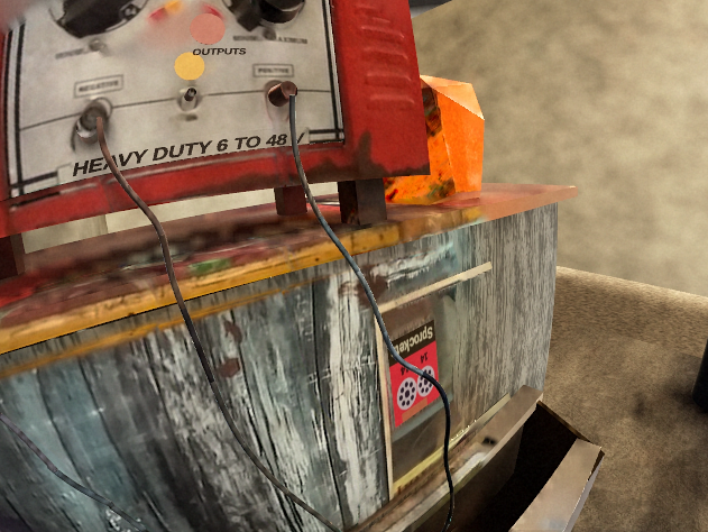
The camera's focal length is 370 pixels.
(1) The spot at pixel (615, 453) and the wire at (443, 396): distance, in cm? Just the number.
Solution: 115.1
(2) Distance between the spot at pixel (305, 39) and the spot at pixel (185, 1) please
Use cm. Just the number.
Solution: 8.3
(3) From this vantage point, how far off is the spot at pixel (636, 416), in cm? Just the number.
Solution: 99.3
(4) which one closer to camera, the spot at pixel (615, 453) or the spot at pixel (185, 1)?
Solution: spot at pixel (185, 1)
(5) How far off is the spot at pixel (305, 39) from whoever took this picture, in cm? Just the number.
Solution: 21.1
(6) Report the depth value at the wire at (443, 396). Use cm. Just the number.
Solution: 21.0
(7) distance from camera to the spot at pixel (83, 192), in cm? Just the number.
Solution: 15.5
